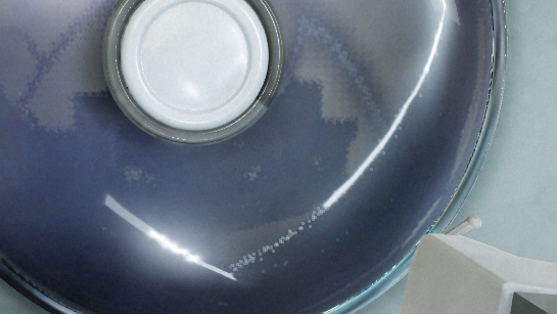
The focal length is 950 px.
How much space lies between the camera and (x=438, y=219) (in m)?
0.195

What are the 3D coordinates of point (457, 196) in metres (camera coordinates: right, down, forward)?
(0.036, 0.008, 0.195)

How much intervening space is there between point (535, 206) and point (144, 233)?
0.270ft

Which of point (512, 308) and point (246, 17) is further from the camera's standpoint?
point (246, 17)

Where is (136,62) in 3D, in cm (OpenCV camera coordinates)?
(-2.4, -1.6, 16.2)

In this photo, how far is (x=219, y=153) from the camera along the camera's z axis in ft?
0.594

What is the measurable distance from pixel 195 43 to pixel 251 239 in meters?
0.043

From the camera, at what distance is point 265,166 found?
0.598ft

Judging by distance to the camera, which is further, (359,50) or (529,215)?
(529,215)

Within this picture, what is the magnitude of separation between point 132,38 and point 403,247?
70mm

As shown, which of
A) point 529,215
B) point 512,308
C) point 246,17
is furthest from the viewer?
point 529,215

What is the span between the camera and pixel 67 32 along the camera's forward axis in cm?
17.6

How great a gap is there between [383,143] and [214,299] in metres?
0.045

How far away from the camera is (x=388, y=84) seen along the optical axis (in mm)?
183

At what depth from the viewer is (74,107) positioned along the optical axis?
0.583ft

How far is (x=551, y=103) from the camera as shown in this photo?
0.201m

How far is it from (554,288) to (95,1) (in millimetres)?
114

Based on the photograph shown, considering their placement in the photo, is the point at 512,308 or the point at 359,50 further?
the point at 359,50

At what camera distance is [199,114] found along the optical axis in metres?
0.164

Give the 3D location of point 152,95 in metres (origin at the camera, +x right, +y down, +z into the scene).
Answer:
(-0.022, -0.011, 0.163)

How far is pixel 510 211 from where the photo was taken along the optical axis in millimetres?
203

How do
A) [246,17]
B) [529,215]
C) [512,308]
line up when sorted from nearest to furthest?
1. [512,308]
2. [246,17]
3. [529,215]
